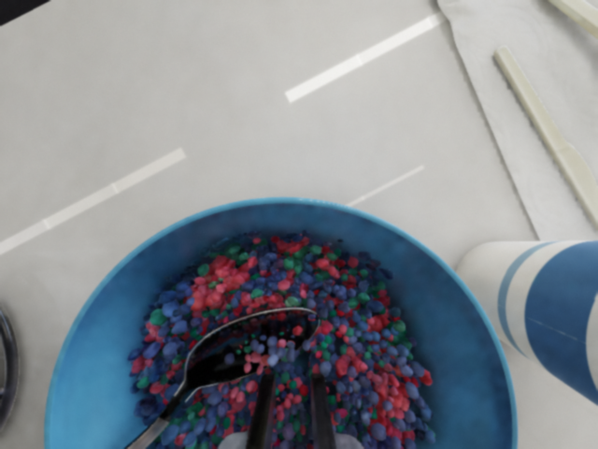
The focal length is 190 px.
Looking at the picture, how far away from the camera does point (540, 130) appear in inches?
5.28

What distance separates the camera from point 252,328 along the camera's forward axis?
0.099 metres

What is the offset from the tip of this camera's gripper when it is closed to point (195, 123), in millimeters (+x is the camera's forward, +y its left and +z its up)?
(28, 70, 163)

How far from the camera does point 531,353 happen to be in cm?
9.2

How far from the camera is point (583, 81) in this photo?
0.137m

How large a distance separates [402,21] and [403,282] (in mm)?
181

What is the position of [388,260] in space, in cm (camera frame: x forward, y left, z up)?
(9.2, -4.2, -1.7)

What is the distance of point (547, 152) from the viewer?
0.447ft

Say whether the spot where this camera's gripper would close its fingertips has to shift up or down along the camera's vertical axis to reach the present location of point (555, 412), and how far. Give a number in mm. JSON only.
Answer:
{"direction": "down", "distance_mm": 42}

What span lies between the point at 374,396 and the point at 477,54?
0.229 meters

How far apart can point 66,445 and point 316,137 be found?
191 mm

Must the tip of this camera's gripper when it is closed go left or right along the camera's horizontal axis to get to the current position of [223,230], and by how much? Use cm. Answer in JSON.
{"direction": "left", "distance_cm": 3.0}

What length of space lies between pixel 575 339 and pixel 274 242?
0.410 feet

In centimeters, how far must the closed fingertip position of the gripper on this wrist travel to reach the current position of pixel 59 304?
17.0

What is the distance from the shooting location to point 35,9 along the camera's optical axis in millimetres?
137

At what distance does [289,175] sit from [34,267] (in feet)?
0.625

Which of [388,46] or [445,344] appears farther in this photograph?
[388,46]

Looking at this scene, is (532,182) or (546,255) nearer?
(546,255)

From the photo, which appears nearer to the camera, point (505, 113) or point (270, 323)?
point (270, 323)

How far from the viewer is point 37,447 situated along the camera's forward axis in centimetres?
13.5

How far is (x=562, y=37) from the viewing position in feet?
0.449

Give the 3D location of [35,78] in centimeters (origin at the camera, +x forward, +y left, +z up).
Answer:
(13.7, 18.7, 10.4)

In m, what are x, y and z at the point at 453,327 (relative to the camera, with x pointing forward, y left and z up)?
(0.085, -0.068, -0.046)

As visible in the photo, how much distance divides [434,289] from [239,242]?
0.307ft

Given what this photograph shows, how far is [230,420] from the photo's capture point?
105 millimetres
